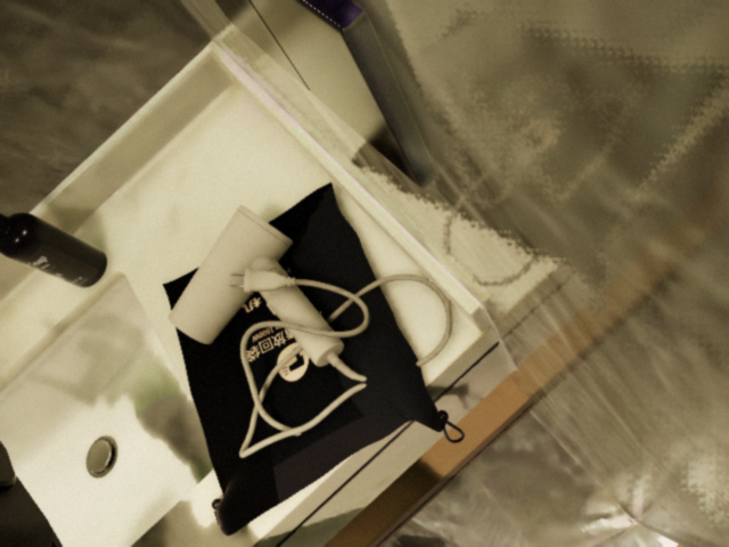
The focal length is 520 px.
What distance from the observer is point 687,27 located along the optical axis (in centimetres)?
6.3

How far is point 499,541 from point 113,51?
1.208 meters

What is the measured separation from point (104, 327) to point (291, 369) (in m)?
0.399

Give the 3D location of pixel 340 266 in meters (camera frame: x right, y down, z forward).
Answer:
(-0.027, -0.008, 0.577)

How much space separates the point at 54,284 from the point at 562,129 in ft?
2.683

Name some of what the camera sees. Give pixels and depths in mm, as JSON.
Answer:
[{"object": "black soap pump bottle", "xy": [42, 239], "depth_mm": 642}, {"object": "white dryer cord", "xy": [253, 282], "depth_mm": 537}, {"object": "metal drain stopper", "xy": [105, 448], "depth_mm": 821}]

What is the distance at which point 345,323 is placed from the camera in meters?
0.553

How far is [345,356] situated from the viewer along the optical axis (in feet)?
1.757

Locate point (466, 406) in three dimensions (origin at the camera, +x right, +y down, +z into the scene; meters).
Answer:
(0.127, 0.165, 0.650)

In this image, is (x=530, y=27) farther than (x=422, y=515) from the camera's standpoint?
No

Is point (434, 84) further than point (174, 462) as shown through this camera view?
No

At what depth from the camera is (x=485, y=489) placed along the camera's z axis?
4.056 ft

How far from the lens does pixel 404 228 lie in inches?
19.80

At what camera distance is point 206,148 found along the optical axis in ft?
2.455

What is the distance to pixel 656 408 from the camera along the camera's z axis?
0.217 m

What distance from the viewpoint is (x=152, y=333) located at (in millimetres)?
824

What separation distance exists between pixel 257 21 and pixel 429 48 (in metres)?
0.144

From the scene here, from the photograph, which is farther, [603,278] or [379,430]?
[379,430]
